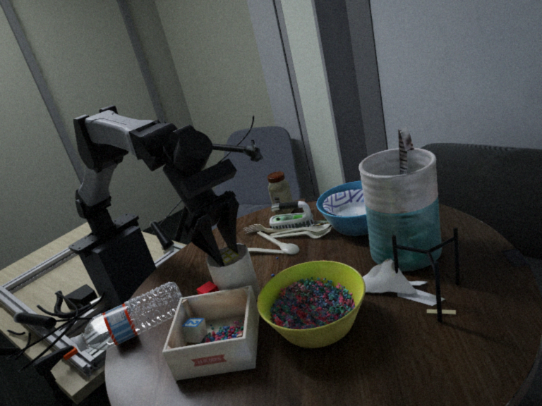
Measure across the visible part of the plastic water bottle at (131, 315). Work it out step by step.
Real size ≈ 6.5 cm
Edges: (124, 301), (140, 334)
Size in the image = √((140 − 124)² + (334 − 301)²) = 37 px
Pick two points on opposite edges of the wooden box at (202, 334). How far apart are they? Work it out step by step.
Real size ≈ 15.1 cm
Edges: (166, 340), (258, 325)
Size in the image = √((258 − 166)² + (340 − 325)²) = 93 px
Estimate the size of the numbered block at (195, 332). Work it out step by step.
Real size ≈ 4.4 cm
Edges: (192, 318), (197, 342)
Size in the image = √((197 − 192)² + (342 − 318)²) = 25 px
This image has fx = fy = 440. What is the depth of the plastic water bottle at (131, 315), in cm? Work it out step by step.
Depth = focal length × real size ÷ size in the image = 440 × 6.5 ÷ 37 = 77.3 cm
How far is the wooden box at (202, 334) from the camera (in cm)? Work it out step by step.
Depth = focal length × real size ÷ size in the image = 440 × 15.1 ÷ 93 = 71.4 cm
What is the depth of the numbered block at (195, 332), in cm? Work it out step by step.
Depth = focal length × real size ÷ size in the image = 440 × 4.4 ÷ 25 = 77.4 cm
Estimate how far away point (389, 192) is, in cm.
73.0
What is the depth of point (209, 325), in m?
0.779
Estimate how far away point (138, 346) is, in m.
0.781
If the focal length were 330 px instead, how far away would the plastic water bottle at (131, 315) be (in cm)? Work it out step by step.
Depth = focal length × real size ÷ size in the image = 330 × 6.5 ÷ 37 = 58.0 cm
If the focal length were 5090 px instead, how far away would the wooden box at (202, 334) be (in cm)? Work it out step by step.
Depth = focal length × real size ÷ size in the image = 5090 × 15.1 ÷ 93 = 826.4 cm
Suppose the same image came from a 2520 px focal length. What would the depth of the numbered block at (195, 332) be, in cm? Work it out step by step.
Depth = focal length × real size ÷ size in the image = 2520 × 4.4 ÷ 25 = 443.5 cm
